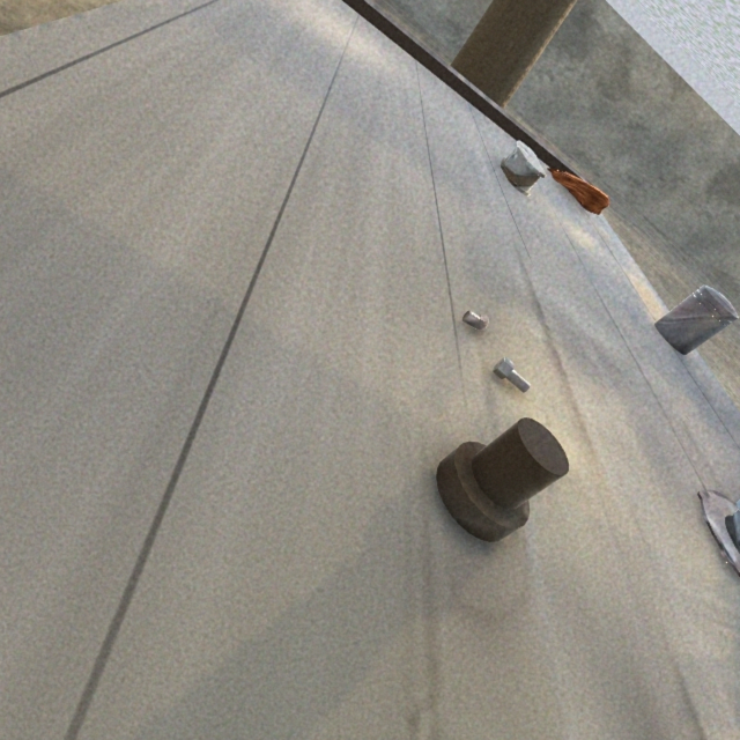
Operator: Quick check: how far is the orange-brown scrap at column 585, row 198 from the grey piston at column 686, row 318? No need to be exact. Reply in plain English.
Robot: Around 38 centimetres, point to point.
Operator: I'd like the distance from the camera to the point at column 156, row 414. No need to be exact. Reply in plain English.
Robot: 16 centimetres from the camera.
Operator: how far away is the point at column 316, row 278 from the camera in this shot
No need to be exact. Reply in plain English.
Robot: 26 centimetres from the camera.
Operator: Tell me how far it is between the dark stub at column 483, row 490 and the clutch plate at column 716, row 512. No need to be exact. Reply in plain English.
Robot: Estimated: 25 centimetres.
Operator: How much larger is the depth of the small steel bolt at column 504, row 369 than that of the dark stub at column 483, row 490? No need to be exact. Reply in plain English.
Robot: The small steel bolt at column 504, row 369 sits 10 centimetres further back.
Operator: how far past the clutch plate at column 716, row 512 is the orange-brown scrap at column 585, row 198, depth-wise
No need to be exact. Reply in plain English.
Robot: Looks like 55 centimetres.
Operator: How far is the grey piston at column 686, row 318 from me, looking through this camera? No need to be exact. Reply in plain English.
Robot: Maybe 62 centimetres.
